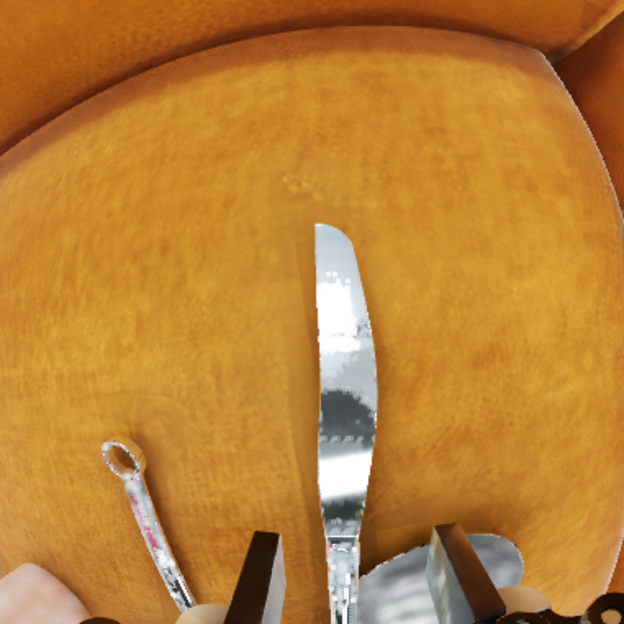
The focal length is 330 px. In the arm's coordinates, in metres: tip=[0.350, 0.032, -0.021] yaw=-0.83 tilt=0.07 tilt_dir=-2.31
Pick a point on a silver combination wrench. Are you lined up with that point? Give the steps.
Silver combination wrench: pixel (172, 582)
Spot straight below the gripper: (355, 514)
Offset right in the picture ≈ -0.081 m
Offset up in the picture ≈ -0.053 m
Picture right, in the arm's axes = (cos(yaw), sin(yaw)) = (cos(-0.83), sin(-0.83)) = (0.675, -0.738)
Picture up, in the arm's axes = (-sin(yaw), cos(yaw)) = (0.738, 0.675)
Move = offset right · picture right + offset up · picture up = -0.081 · (0.675, -0.738) + (-0.053) · (0.738, 0.675) = (-0.094, 0.024) m
New position = tip + move = (0.350, 0.032) + (-0.094, 0.024) = (0.256, 0.056) m
Distance to move = √((-0.094)² + 0.024²) = 0.097 m
Lined up (within 0.02 m)? 0.097 ≥ 0.02, so no
